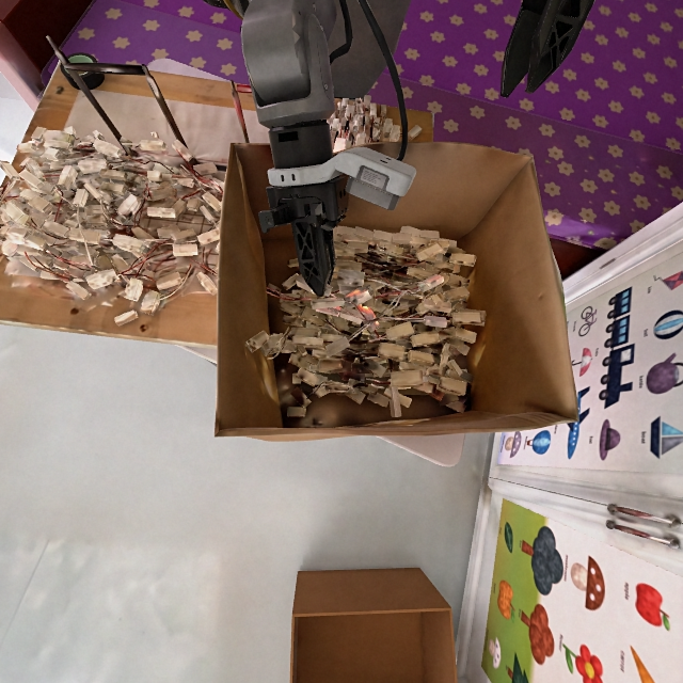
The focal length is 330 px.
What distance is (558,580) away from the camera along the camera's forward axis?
0.748 meters

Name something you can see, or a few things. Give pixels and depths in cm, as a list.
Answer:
- thin dark rod (80, 66): 36.5 cm

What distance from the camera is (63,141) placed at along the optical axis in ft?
1.480

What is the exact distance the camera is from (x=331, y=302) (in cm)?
32.8

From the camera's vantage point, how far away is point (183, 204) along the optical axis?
1.490ft

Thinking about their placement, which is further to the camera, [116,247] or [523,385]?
[116,247]

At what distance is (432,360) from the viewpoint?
0.350 metres

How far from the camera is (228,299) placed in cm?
28.0

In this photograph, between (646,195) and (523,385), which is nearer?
(523,385)

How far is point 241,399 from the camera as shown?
11.19 inches

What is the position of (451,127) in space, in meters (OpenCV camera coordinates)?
(0.337, -0.653, 1.017)

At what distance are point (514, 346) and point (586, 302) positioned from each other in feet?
2.613

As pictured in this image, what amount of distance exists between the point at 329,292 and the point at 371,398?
135 mm

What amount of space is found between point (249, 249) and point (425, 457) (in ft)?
1.089

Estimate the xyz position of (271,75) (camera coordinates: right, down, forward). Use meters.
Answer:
(-0.048, -0.183, 0.229)

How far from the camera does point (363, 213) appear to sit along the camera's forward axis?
1.262ft

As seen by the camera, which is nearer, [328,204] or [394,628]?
[328,204]

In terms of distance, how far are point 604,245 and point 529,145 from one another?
376 millimetres
